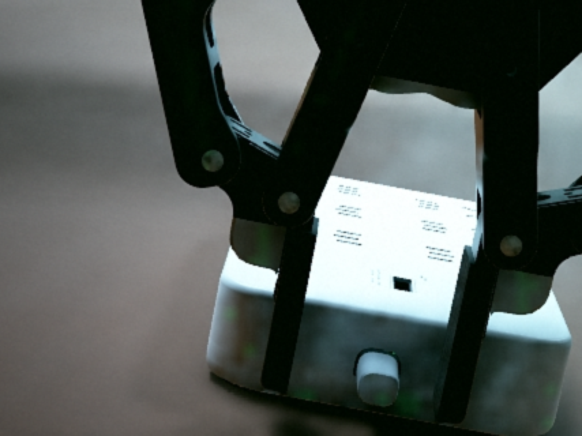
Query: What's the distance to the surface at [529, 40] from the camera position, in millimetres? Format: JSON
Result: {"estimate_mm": 381}
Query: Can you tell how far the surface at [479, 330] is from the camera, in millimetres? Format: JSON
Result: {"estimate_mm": 402}
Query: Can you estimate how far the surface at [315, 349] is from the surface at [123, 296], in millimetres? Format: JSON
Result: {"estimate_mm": 89}
